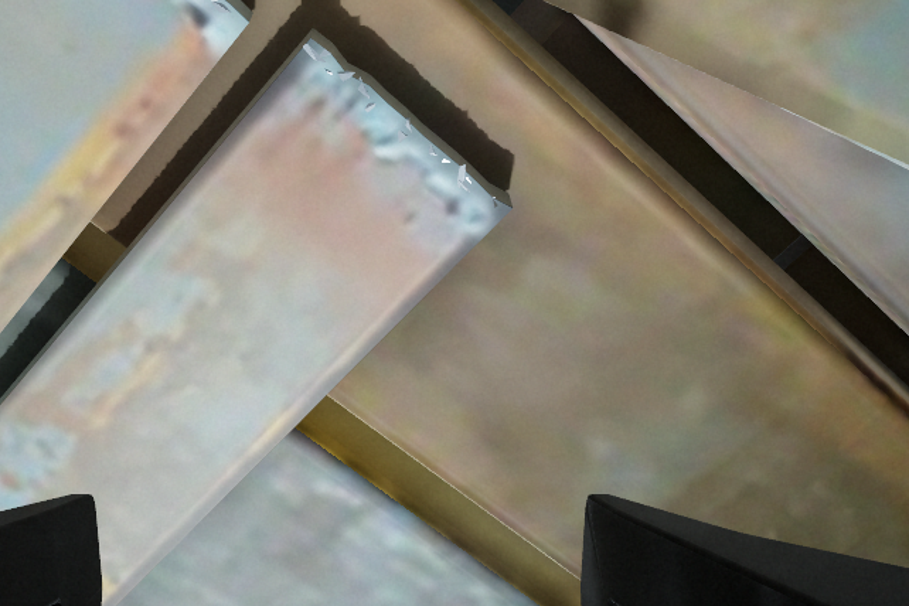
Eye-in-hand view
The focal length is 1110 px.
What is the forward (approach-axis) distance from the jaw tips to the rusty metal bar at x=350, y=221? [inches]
2.4 inches.
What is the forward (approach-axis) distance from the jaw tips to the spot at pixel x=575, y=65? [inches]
4.0 inches.
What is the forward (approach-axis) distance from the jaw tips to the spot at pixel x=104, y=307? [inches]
2.5 inches.
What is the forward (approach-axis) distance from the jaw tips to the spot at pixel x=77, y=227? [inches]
2.4 inches.
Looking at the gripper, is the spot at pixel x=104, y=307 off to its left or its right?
Left.
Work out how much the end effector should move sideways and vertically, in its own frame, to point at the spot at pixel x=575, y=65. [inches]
Right by 1.7 inches and up by 1.8 inches.
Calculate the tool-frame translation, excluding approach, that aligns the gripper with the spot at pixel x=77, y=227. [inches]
Left by 1.8 inches and up by 0.9 inches.
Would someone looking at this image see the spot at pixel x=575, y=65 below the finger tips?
No.
